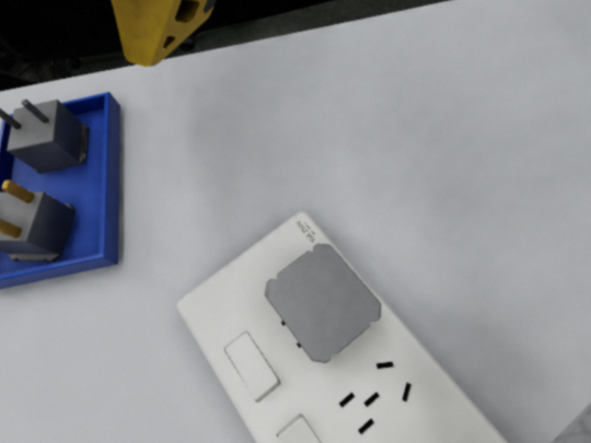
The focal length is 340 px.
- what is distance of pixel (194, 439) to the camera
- Its depth is about 17.6 cm.
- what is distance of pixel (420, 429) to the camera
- Its depth is about 15.0 cm.
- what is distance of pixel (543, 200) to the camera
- Its depth is about 21.1 cm.
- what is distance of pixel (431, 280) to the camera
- Its depth is about 19.8 cm.
